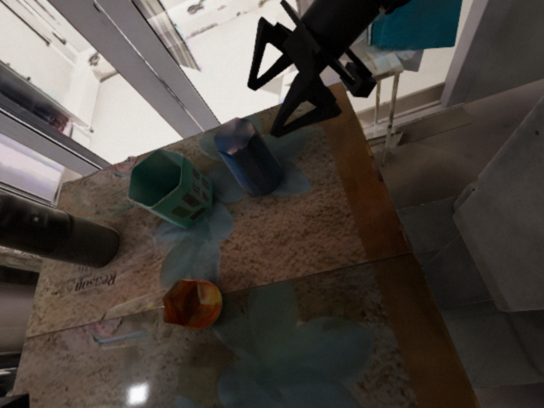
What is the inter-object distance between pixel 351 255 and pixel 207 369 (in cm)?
24.9

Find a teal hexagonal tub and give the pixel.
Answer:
[191,199]

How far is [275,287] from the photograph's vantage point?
1.211 ft

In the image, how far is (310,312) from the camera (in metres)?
0.34

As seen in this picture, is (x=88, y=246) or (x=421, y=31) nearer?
(x=88, y=246)

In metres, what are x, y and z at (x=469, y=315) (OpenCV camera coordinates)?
(0.535, 0.302, 0.705)

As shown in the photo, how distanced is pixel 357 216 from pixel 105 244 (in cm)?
43.0

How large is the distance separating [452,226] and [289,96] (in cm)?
78.3

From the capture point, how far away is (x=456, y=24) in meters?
0.73

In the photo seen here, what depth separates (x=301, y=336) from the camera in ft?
1.10

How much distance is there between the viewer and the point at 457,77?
1.06 metres

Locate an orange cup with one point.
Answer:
[190, 310]

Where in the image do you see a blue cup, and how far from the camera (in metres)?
(243, 144), 0.339 metres

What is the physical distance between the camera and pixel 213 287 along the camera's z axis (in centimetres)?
37.0

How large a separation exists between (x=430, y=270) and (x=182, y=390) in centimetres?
66.6

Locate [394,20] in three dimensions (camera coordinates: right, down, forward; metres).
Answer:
(0.326, -0.490, 0.696)

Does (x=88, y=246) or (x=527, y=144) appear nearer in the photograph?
(x=527, y=144)

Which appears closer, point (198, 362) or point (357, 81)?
point (357, 81)

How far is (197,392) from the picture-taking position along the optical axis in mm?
343

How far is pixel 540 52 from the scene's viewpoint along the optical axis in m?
1.01
